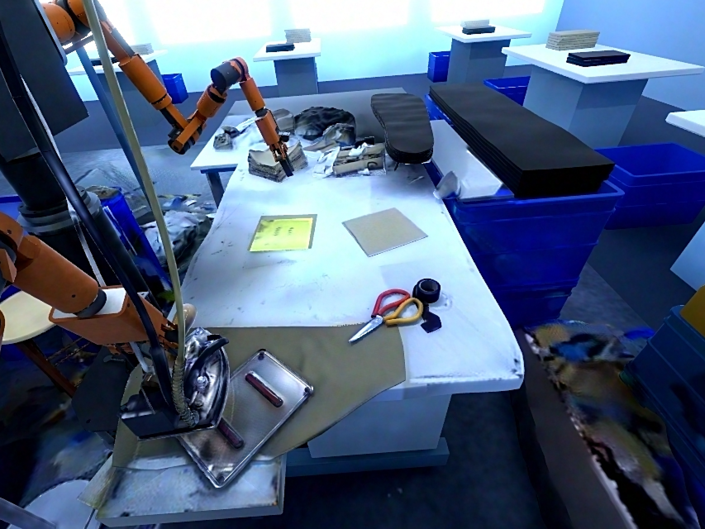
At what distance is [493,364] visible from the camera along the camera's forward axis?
2.202 ft

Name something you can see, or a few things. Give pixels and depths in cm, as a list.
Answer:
- metal iron rest plate [220,451]: 55.3 cm
- black hose [44,148]: 27.3 cm
- brown mat [348,378]: 65.5 cm

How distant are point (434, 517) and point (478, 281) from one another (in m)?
0.838

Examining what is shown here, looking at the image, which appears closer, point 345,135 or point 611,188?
point 611,188

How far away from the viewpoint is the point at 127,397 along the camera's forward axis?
637 millimetres

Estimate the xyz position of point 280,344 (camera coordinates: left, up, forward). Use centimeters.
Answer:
(15.6, -17.1, 72.4)

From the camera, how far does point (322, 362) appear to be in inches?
26.98

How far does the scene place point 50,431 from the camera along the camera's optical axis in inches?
54.19

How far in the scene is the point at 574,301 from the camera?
6.032 ft

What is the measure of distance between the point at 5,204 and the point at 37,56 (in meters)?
1.437

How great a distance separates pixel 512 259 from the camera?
1281 mm

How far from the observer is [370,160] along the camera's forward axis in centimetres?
131.7

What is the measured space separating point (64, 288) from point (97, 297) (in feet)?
0.148

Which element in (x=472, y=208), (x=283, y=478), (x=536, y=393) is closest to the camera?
(x=283, y=478)

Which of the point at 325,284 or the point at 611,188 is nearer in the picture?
the point at 325,284

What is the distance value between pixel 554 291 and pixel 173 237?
7.193 ft

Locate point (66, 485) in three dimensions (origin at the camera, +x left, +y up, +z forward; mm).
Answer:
(1046, -808, 1196)

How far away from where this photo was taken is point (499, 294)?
1396mm
